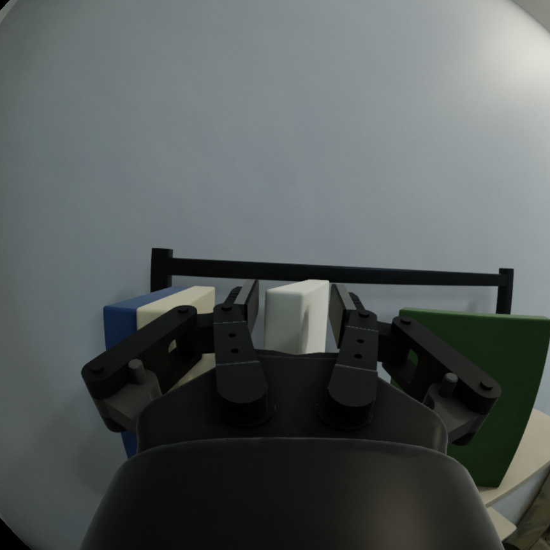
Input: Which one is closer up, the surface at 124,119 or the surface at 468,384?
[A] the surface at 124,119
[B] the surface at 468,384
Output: B
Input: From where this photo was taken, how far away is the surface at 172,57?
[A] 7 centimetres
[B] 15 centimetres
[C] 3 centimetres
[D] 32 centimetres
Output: D
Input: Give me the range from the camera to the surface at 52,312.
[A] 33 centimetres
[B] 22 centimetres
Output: A
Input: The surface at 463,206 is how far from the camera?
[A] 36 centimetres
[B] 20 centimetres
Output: A
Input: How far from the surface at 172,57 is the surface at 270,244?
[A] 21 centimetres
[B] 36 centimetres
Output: B
